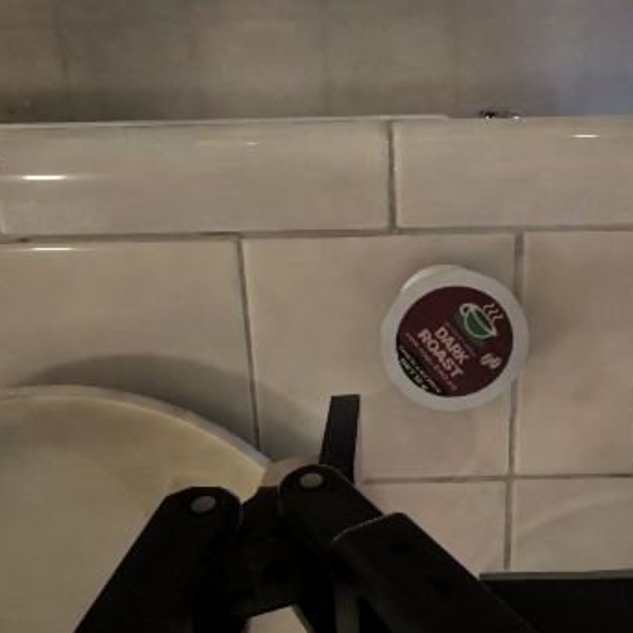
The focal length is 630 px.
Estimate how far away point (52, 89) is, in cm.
109.3
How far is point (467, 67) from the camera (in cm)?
108.2
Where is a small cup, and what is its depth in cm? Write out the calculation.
Position in the image: (450, 317)
Opposite edges: (421, 405), (486, 276)
Apparent size = sqrt((486 - 421)^2 + (405 - 276)^2) = 144 px
True size: about 5.1 cm
Distance = focal length * true size / apparent size = 630 * 5.1 / 144 = 22.3 cm
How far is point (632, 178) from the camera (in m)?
0.24
